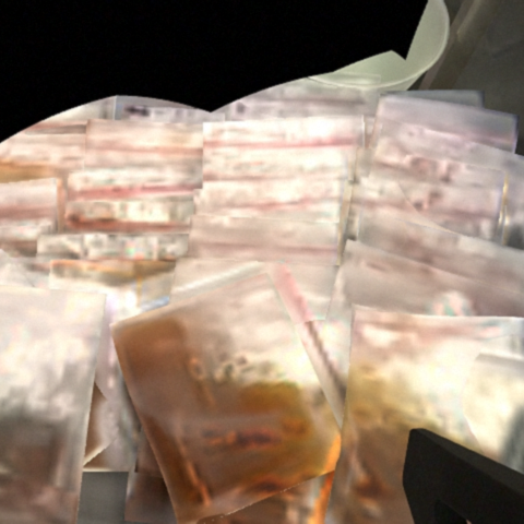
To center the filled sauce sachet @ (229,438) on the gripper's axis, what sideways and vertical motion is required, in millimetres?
23 mm right / 69 mm down.
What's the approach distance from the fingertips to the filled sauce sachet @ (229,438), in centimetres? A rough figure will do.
Approx. 10 cm.
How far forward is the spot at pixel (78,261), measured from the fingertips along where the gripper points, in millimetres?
Approx. 158 mm.
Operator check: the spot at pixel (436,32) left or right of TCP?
Right.
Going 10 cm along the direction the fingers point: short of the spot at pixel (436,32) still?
Yes.
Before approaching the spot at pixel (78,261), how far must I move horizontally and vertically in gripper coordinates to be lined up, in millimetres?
45 mm left / 16 mm down.
